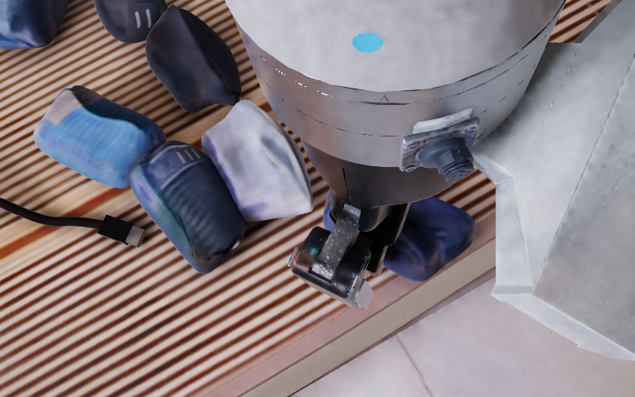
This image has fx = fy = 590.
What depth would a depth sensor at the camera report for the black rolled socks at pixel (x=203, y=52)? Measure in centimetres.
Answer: 39.6 centimetres
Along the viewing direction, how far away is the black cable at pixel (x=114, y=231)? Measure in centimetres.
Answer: 39.6 centimetres
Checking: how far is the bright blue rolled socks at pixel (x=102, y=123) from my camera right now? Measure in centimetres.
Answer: 38.4 centimetres
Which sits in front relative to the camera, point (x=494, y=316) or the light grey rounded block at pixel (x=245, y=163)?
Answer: The light grey rounded block at pixel (x=245, y=163)
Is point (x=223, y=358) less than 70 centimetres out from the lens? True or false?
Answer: True
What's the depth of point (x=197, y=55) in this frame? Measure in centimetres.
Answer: 39.6 centimetres
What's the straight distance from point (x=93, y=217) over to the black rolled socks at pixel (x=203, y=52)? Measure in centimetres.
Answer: 13.9 centimetres
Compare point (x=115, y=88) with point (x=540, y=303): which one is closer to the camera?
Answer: Point (x=540, y=303)
